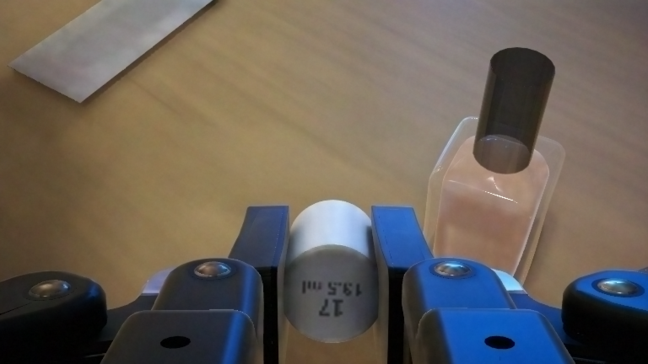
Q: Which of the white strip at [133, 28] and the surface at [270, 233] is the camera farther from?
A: Of the white strip at [133, 28] and the surface at [270, 233], the one with the larger depth is the white strip at [133, 28].
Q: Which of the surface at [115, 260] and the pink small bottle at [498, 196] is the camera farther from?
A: Of the surface at [115, 260] and the pink small bottle at [498, 196], the one with the larger depth is the surface at [115, 260].
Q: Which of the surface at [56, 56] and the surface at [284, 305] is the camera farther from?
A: Of the surface at [56, 56] and the surface at [284, 305], the one with the larger depth is the surface at [56, 56].
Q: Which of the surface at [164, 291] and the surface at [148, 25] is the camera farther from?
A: Of the surface at [164, 291] and the surface at [148, 25], the one with the larger depth is the surface at [148, 25].
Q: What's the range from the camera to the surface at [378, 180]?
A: Looking through the camera, the surface at [378, 180] is about 9 inches away.
